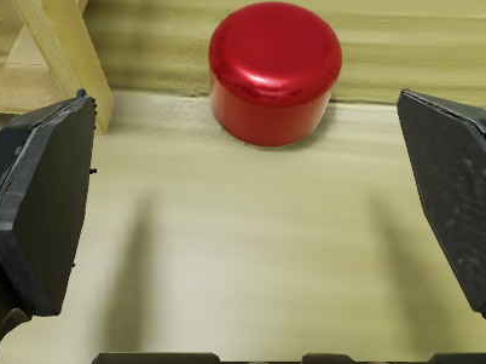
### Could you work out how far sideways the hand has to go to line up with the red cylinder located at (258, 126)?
Best guess: 0.010m right.

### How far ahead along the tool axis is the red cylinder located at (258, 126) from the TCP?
Estimated 0.030m.

